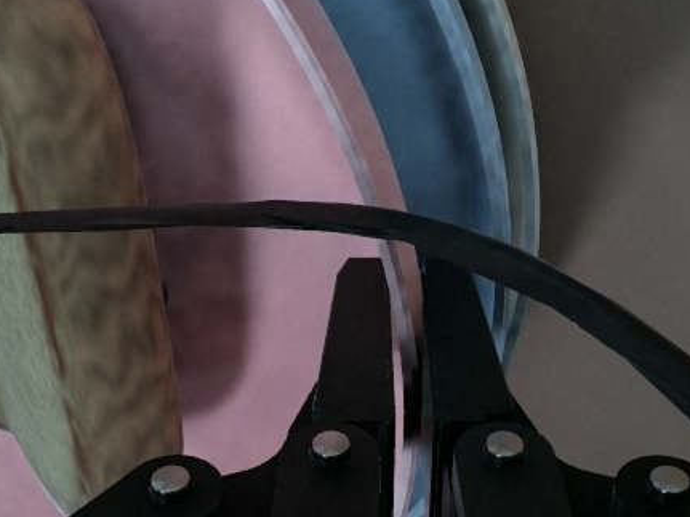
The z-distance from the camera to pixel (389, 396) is 6.1 in.
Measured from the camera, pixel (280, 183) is 7.8 in away.
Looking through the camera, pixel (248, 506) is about 5.7 in away.
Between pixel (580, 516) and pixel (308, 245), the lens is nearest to pixel (580, 516).
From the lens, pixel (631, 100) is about 8.5 in away.
